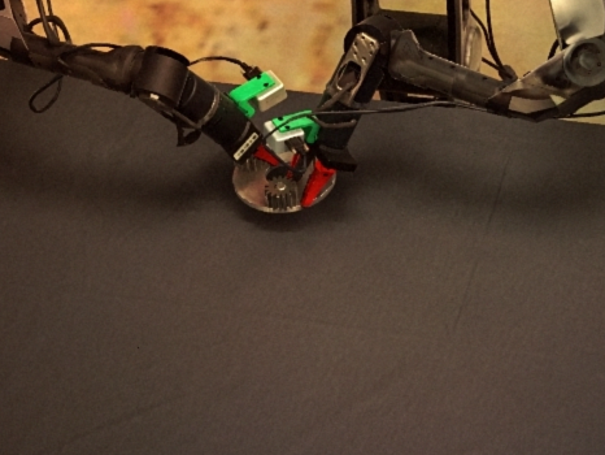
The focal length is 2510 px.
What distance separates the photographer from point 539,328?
314.3 cm

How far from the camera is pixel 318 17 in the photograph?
201.27 inches

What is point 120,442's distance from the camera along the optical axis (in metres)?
3.065

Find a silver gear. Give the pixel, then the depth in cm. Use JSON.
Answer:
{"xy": [279, 195], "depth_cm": 326.7}

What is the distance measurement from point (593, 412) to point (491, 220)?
369 millimetres

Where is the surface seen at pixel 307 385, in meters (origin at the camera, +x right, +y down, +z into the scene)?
(0.006, 0.195, 3.107)

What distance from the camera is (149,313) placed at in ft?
10.585

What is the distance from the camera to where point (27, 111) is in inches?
139.86

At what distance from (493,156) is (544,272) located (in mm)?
237

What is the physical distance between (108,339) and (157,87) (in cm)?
32.7

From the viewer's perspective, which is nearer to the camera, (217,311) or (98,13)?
(217,311)

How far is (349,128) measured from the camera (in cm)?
323.5

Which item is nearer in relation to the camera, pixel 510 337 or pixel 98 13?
pixel 510 337

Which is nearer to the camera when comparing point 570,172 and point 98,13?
point 570,172

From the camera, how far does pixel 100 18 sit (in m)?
5.176

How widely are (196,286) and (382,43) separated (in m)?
0.401

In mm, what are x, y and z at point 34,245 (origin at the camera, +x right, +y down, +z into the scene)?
(-357, 23, 3344)

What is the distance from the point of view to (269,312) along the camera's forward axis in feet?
10.525
